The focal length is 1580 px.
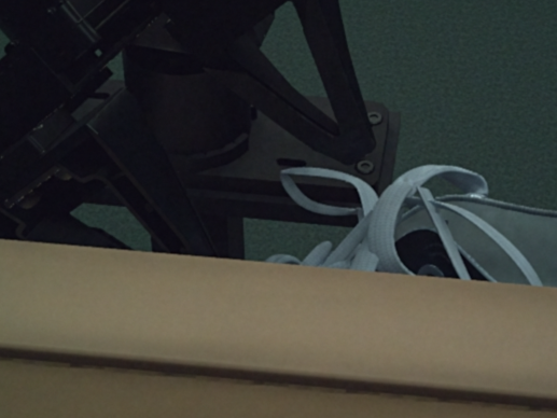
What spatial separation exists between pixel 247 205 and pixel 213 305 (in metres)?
0.56

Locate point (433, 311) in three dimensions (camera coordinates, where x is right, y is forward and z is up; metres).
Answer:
(0.023, 0.231, -0.015)

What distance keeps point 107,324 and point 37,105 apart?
0.722 feet

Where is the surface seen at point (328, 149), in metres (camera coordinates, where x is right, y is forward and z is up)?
(0.017, 0.533, 0.020)

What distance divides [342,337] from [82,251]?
4.3 cm

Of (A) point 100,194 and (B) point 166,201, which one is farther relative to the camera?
(A) point 100,194

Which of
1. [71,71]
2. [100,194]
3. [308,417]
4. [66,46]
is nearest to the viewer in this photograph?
[308,417]

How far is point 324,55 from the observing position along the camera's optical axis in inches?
20.26

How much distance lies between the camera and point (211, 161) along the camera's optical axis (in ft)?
2.58

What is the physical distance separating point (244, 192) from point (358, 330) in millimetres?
563

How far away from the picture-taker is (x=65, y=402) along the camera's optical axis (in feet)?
0.73

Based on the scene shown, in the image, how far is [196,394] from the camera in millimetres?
223

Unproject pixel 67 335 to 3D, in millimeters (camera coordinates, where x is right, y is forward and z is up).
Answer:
(-30, 229, -18)

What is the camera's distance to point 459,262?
46.3 cm

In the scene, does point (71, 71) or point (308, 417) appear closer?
point (308, 417)

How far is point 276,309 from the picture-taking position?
232mm

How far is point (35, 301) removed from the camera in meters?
0.23

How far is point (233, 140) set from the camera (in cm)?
79.0

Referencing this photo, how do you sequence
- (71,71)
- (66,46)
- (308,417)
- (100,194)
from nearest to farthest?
(308,417) < (66,46) < (71,71) < (100,194)

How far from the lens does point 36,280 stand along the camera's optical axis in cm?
23.7

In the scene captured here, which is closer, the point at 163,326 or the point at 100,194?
the point at 163,326

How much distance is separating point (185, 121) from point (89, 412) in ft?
1.82

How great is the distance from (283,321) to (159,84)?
1.757ft
